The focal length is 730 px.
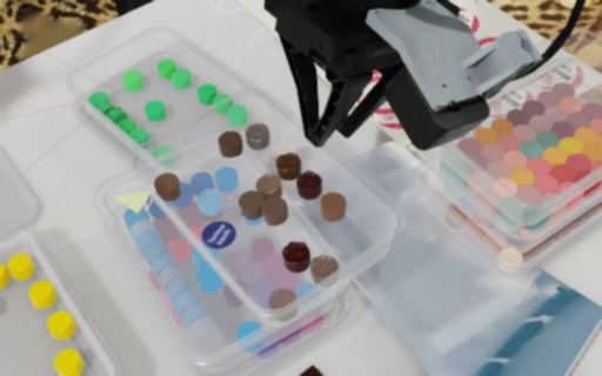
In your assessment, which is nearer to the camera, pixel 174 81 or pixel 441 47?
pixel 441 47

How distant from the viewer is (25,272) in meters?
0.548

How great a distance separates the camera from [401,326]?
20.25 inches

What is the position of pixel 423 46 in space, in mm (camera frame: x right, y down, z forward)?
(63, -73, 377)

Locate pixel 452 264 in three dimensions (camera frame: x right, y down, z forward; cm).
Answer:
(11.2, 5.7, 54.6)

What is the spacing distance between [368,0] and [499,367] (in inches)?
9.81

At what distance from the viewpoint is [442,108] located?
368 millimetres

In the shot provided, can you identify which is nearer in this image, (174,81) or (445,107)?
(445,107)

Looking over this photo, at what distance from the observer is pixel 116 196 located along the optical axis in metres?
0.525

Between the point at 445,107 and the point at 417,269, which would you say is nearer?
the point at 445,107

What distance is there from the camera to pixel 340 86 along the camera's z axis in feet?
1.395

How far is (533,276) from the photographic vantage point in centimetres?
53.7

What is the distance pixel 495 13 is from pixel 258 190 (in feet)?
1.234

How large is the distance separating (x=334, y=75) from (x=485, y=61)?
0.087m

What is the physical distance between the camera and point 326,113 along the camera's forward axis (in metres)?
0.452

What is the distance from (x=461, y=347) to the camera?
19.76 inches

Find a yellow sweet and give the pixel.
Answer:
[40, 297]

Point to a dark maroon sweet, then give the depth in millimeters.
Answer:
[295,255], 465 millimeters

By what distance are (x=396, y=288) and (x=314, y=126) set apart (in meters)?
0.142
